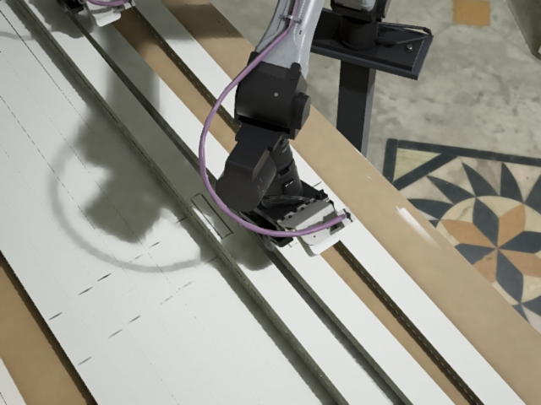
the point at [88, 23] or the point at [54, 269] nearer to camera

The point at [54, 269]

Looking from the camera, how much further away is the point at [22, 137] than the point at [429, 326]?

About 0.6 ft

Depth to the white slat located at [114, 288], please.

About 4.2 ft

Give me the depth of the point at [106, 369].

About 4.0 ft

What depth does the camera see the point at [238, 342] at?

About 4.0 ft

